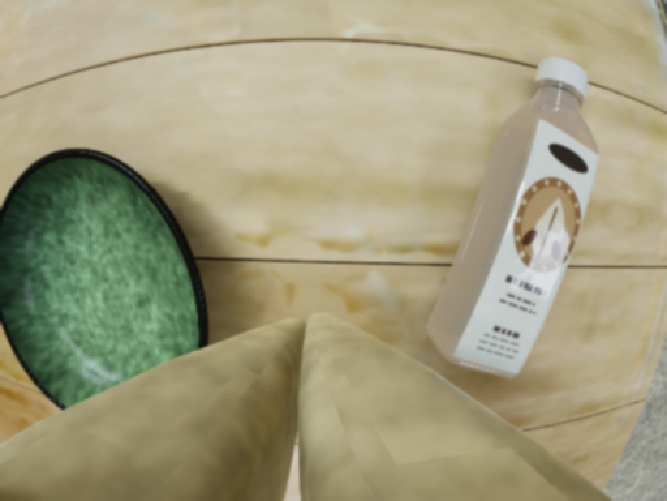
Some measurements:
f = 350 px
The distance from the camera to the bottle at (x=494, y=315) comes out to 17.2 centimeters.
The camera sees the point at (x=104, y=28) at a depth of 19.7 centimeters.
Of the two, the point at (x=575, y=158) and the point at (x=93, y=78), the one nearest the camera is the point at (x=575, y=158).
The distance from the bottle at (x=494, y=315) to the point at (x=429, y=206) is 8.3 centimeters.
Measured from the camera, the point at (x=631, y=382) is 24.5 centimeters away.
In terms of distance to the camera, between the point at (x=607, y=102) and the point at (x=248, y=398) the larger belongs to the point at (x=607, y=102).
